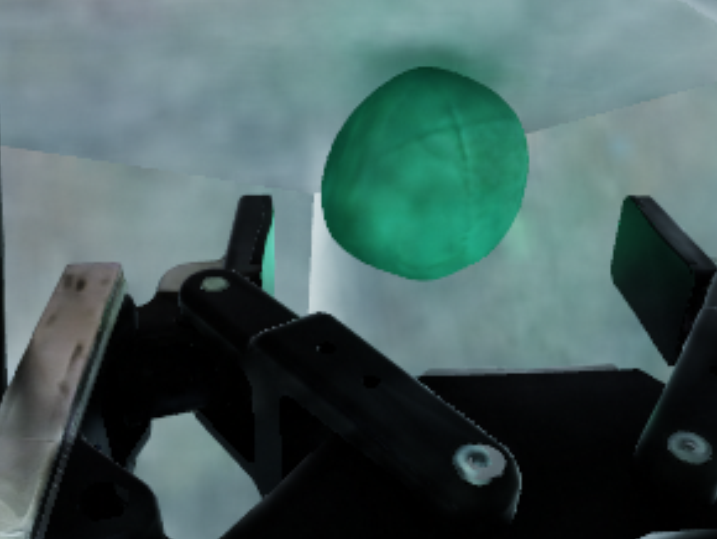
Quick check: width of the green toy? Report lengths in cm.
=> 5.8
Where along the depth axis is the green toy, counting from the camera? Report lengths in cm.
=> 20.1
